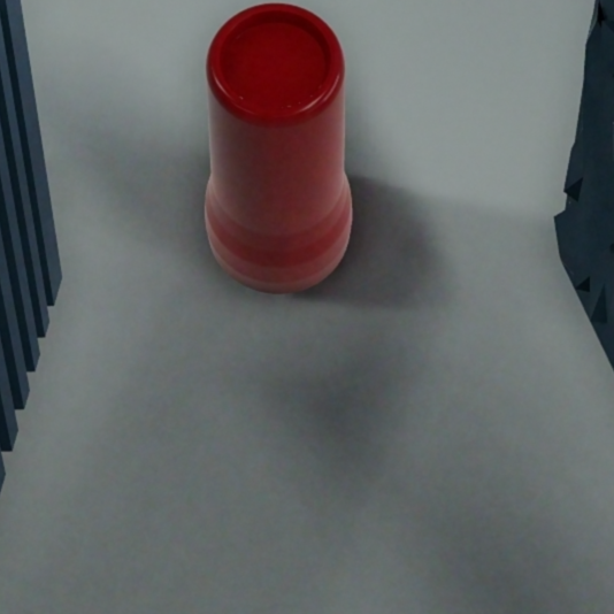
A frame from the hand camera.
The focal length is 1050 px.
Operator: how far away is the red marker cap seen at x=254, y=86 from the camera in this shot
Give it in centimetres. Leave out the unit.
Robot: 7.5
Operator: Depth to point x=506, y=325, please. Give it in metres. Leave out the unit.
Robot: 0.102
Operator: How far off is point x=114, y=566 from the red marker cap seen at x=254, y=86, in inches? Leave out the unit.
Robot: 1.8
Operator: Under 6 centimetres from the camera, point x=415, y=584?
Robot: No.
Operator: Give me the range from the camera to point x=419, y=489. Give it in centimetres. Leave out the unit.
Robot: 9.7
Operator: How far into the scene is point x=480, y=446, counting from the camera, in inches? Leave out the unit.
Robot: 3.9
